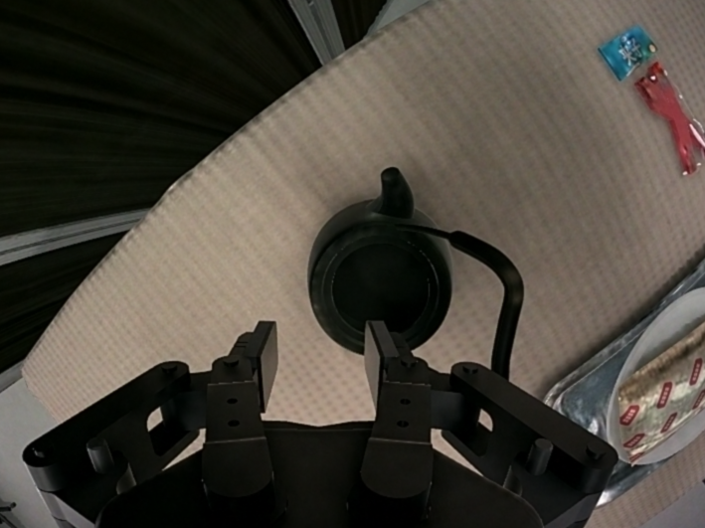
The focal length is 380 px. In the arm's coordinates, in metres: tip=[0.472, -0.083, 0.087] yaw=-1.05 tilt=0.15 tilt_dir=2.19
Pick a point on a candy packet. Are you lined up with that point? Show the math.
Candy packet: pixel (630, 62)
Where the gripper would land: (346, 276)
Gap right in the picture ≈ 0.218 m
Gap up in the picture ≈ 0.178 m
Picture right, in the arm's axes = (cos(yaw), sin(yaw)) = (cos(-1.05), sin(-1.05)) = (0.498, -0.867)
Picture up, in the arm's axes = (-sin(yaw), cos(yaw)) = (0.867, 0.498)
Move = gap right × picture right + gap up × picture up = 0.218 × (0.498, -0.867) + 0.178 × (0.867, 0.498) = (0.263, -0.100) m
New position = tip + move = (0.472, -0.083) + (0.263, -0.100) = (0.735, -0.183) m
Length of the move = √(0.263² + (-0.100)²) = 0.281 m
Lined up (within 0.02 m)? 0.281 ≥ 0.02, so no
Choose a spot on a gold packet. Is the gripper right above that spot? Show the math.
Gold packet: pixel (660, 400)
Where the gripper would land: (346, 276)
Gap right in the picture ≈ 0.272 m
Gap up in the picture ≈ -0.087 m
Picture right, in the arm's axes = (cos(yaw), sin(yaw)) = (cos(-1.05), sin(-1.05)) = (0.498, -0.867)
Picture up, in the arm's axes = (-sin(yaw), cos(yaw)) = (0.867, 0.498)
Move = gap right × picture right + gap up × picture up = 0.272 × (0.498, -0.867) + (-0.087) × (0.867, 0.498) = (0.060, -0.279) m
New position = tip + move = (0.472, -0.083) + (0.060, -0.279) = (0.532, -0.362) m
Length of the move = √(0.060² + (-0.279)²) = 0.285 m
Lined up (within 0.02 m)? 0.285 ≥ 0.02, so no
